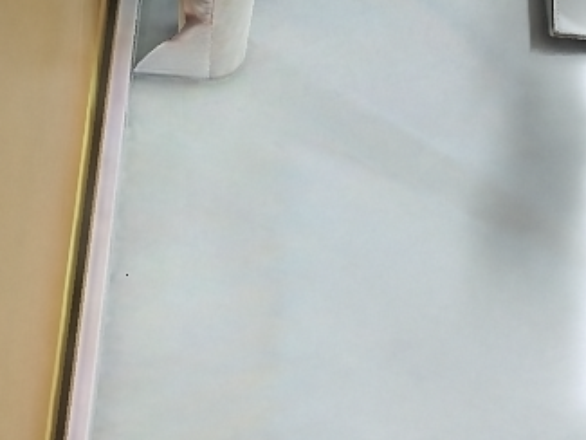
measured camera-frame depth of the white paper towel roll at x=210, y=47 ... 0.72 meters.
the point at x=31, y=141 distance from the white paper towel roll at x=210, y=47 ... 0.27 meters.
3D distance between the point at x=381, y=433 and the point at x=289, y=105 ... 0.31 meters.
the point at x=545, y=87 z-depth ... 0.82 meters.
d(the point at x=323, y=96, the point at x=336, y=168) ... 0.07 meters.
